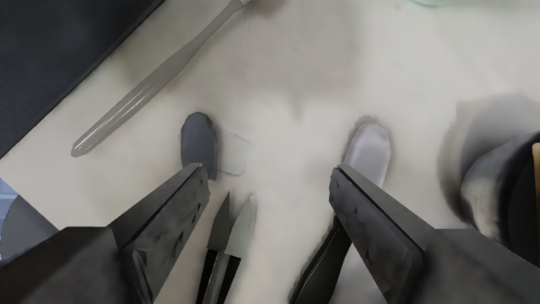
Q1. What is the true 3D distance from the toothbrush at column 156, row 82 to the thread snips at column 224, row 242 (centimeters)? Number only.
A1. 12.0

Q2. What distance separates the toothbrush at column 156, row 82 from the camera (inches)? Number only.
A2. 4.6

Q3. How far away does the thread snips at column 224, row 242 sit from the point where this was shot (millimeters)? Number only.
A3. 127

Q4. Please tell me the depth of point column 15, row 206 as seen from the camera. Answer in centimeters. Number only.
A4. 50.8

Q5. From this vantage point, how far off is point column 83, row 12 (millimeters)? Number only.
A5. 118

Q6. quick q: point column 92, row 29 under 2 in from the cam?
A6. no

